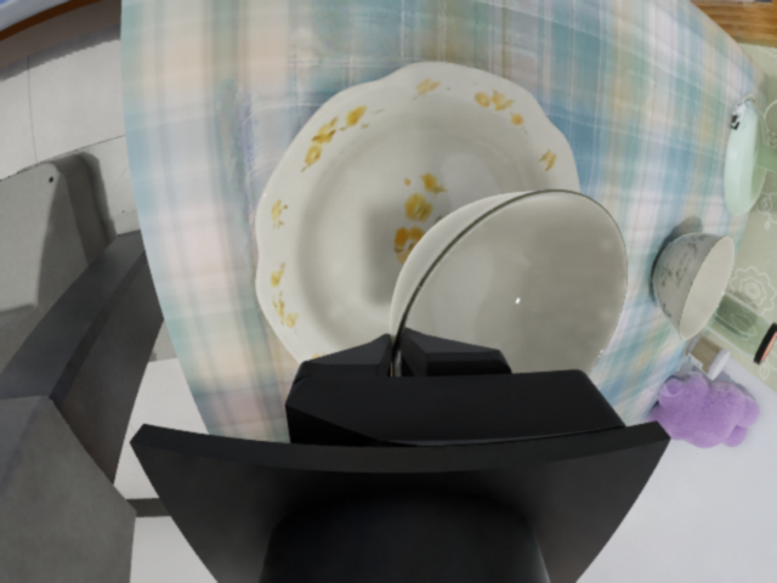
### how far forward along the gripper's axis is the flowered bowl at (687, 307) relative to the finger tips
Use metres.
0.184 m

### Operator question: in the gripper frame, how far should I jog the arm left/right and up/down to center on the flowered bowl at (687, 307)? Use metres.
0.372 m to the right, 0.066 m down

